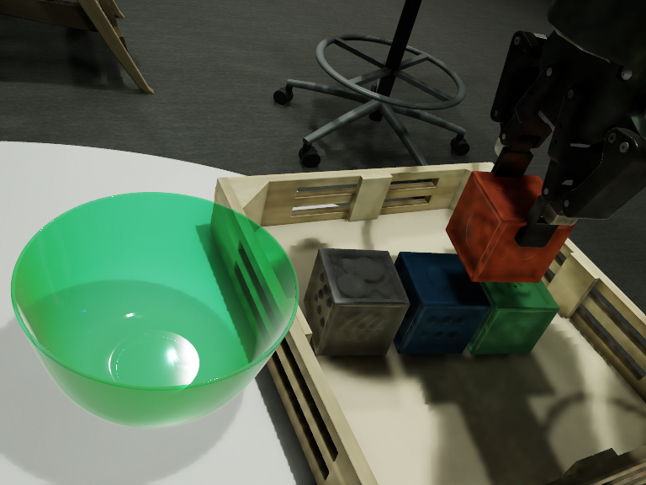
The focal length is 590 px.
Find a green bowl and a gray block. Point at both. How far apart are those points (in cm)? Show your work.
Green bowl: pixel (136, 350), depth ≈ 38.4 cm
Gray block: pixel (373, 299), depth ≈ 39.1 cm
Offset in the image plane ≈ 15.8 cm
Depth offset = 39.1 − 38.4 = 0.7 cm
Total distance = √(offset in the image plane² + depth offset²) = √(15.8² + 0.7²) = 15.8 cm
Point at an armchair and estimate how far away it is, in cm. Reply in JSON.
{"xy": [91, 13], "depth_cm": 184.9}
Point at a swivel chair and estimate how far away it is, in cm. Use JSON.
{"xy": [385, 108], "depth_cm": 205.6}
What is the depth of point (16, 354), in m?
0.365
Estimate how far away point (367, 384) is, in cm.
40.5
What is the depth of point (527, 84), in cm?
39.0
